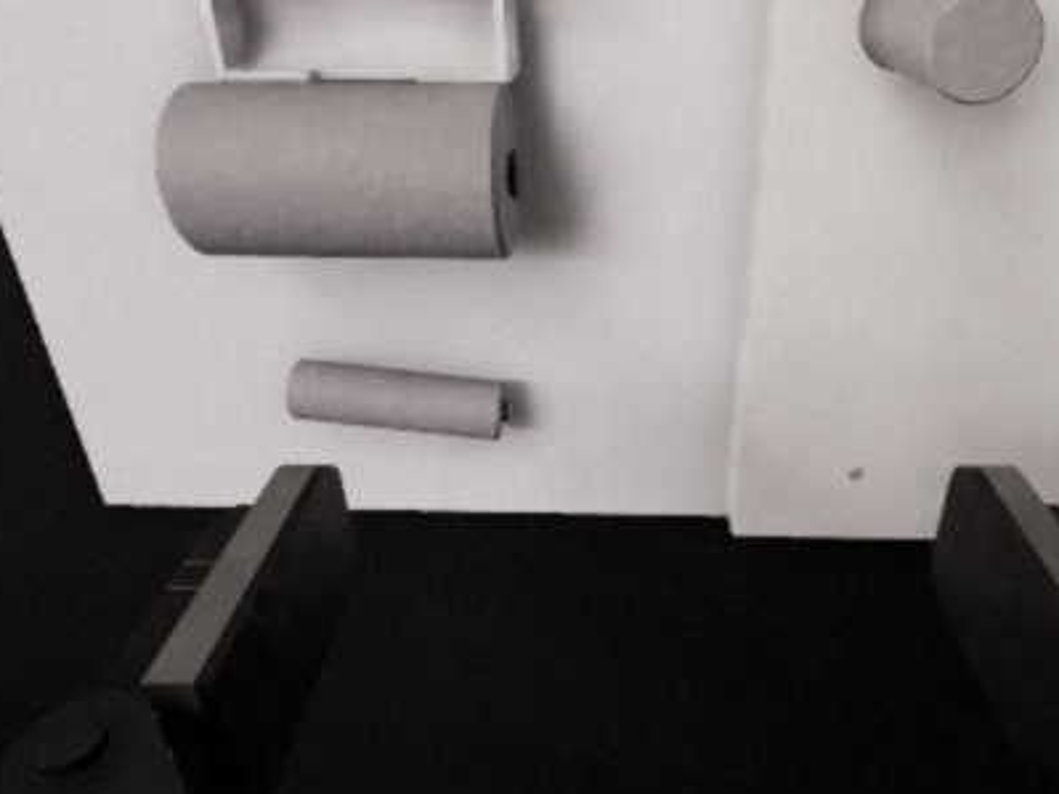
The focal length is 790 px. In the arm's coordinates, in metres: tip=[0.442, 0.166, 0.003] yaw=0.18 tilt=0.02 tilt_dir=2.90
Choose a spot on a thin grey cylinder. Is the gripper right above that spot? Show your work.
Thin grey cylinder: pixel (327, 383)
Spot straight below the gripper: (641, 294)
Error right in the picture ≈ -0.071 m
Error up in the picture ≈ -0.018 m
Picture right, in the arm's axes = (cos(yaw), sin(yaw)) = (cos(0.18), sin(0.18)) = (0.984, 0.179)
Picture up, in the arm's axes = (-sin(yaw), cos(yaw)) = (-0.179, 0.984)
Move = error right × picture right + error up × picture up = -0.071 × (0.984, 0.179) + (-0.018) × (-0.179, 0.984) = (-0.067, -0.030) m
Goal = tip + move = (0.442, 0.166) + (-0.067, -0.030) = (0.375, 0.136) m
Distance to move = √((-0.067)² + (-0.030)²) = 0.073 m
Lined up (within 0.02 m)? 0.073 ≥ 0.02, so no
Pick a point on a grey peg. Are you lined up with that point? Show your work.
Grey peg: pixel (972, 49)
Spot straight below the gripper: (641, 294)
Error right in the picture ≈ 0.044 m
Error up in the picture ≈ 0.059 m
Picture right, in the arm's axes = (cos(yaw), sin(yaw)) = (cos(0.18), sin(0.18)) = (0.984, 0.179)
Picture up, in the arm's axes = (-sin(yaw), cos(yaw)) = (-0.179, 0.984)
Move = error right × picture right + error up × picture up = 0.044 × (0.984, 0.179) + 0.059 × (-0.179, 0.984) = (0.033, 0.066) m
Goal = tip + move = (0.442, 0.166) + (0.033, 0.066) = (0.475, 0.232) m
Distance to move = √(0.033² + 0.066²) = 0.074 m
Lined up (within 0.02 m)? 0.074 ≥ 0.02, so no
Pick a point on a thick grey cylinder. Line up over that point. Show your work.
Thick grey cylinder: pixel (240, 134)
Spot straight below the gripper: (641, 294)
Error right in the picture ≈ -0.071 m
Error up in the picture ≈ 0.042 m
Picture right, in the arm's axes = (cos(yaw), sin(yaw)) = (cos(0.18), sin(0.18)) = (0.984, 0.179)
Picture up, in the arm's axes = (-sin(yaw), cos(yaw)) = (-0.179, 0.984)
Move = error right × picture right + error up × picture up = -0.071 × (0.984, 0.179) + 0.042 × (-0.179, 0.984) = (-0.077, 0.029) m
Goal = tip + move = (0.442, 0.166) + (-0.077, 0.029) = (0.365, 0.195) m
Distance to move = √((-0.077)² + 0.029²) = 0.082 m
Lined up before the move (within 0.02 m)? 0.082 ≥ 0.02, so no
